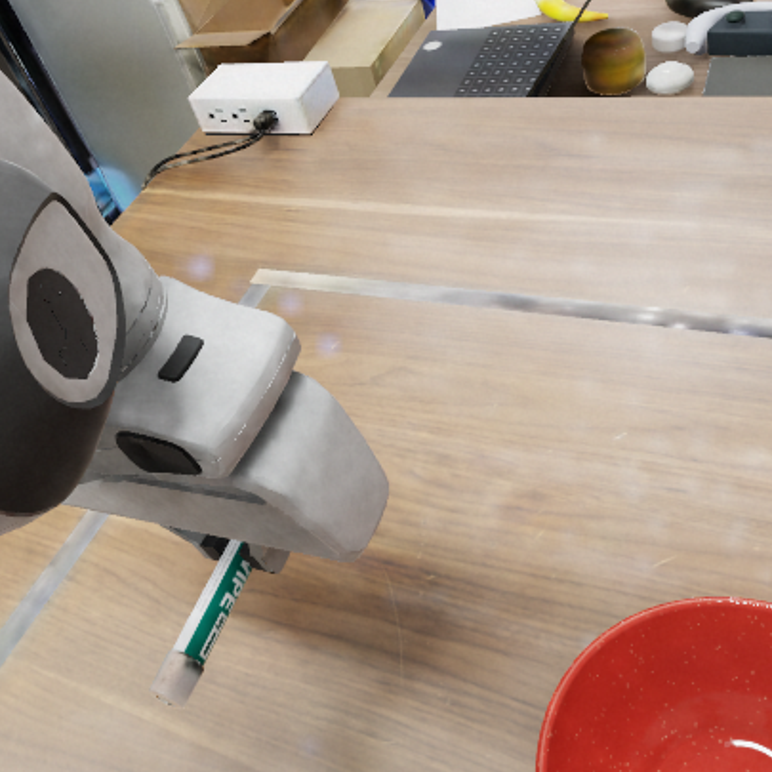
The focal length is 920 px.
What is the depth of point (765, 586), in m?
0.472
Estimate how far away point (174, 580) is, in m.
0.581
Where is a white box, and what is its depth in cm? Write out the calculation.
Pixel: (216, 105)
Endpoints: (188, 98), (338, 98)
Span in pixels = 338 - 188 = 150 px
Physical span: about 15.8 cm
Distance = focal length * physical span / span in pixels = 920 * 15.8 / 150 = 96.9 cm
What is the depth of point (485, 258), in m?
0.718
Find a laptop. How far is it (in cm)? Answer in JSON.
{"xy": [443, 54], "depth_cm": 128.8}
